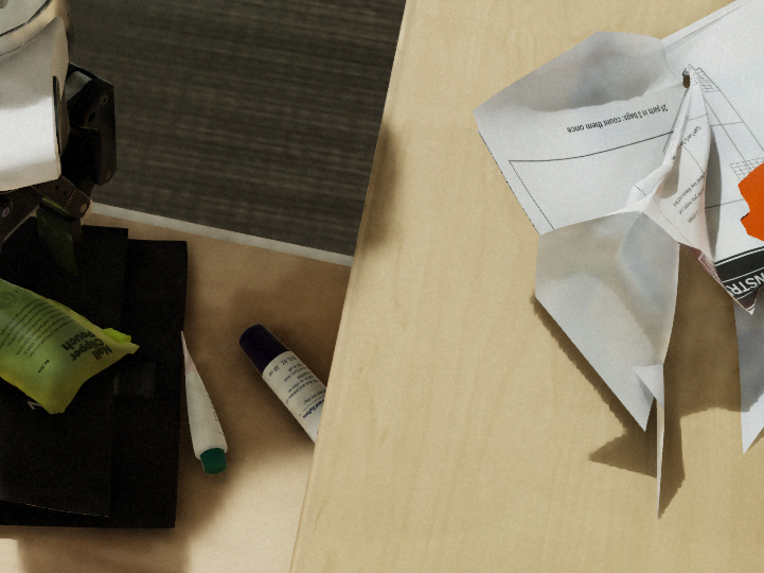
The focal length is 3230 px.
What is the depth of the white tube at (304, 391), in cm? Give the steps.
Real size ≈ 2.0 cm
Edges: (286, 407), (319, 380)
Apparent size = √((319 − 286)² + (407 − 380)²) = 43 px
Depth = focal length × real size ÷ apparent size = 3230 × 2.0 ÷ 43 = 150.2 cm
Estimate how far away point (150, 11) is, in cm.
254.6
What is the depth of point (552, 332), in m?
1.47
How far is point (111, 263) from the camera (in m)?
1.55
